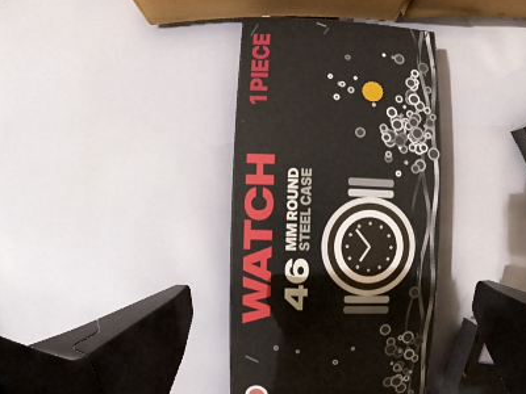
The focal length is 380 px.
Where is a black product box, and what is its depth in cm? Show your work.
Location: (304, 302)
Edges: (230, 229), (440, 236)
Size in pixels = sqrt((440 - 230)^2 + (236 - 229)^2) = 210 px
Actual size: about 8.2 cm
Depth = focal length * actual size / size in pixels = 380 * 8.2 / 210 = 14.8 cm
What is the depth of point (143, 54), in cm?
16.2
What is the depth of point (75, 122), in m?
0.160
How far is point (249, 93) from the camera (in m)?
0.141
